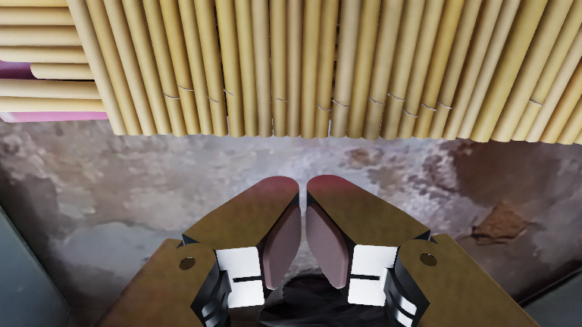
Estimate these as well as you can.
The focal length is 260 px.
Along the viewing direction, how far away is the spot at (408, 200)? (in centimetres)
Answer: 53.5 cm
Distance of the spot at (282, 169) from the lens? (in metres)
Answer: 0.511 m
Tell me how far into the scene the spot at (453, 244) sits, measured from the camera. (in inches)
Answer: 3.4 in
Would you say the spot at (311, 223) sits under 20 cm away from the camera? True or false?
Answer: true
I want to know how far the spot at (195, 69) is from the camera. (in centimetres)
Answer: 11.3 cm
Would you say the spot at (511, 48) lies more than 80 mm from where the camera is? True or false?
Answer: true
